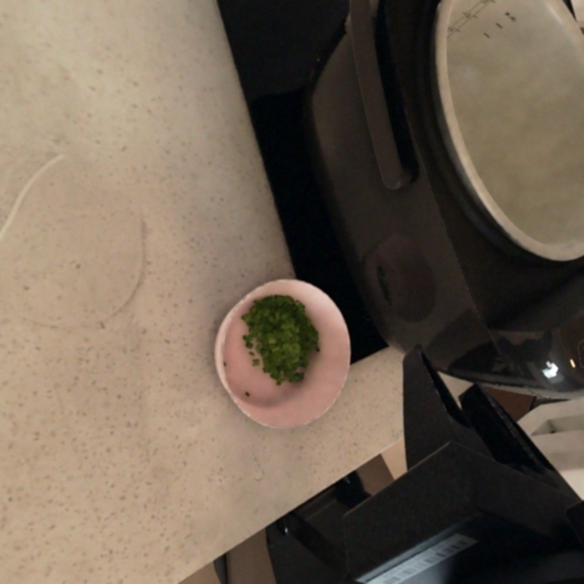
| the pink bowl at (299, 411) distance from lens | 34 cm. |
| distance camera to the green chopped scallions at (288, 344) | 36 cm. |
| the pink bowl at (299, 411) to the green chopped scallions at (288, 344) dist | 6 cm. |
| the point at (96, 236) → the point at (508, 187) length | 40 cm. |
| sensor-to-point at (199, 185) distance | 35 cm. |
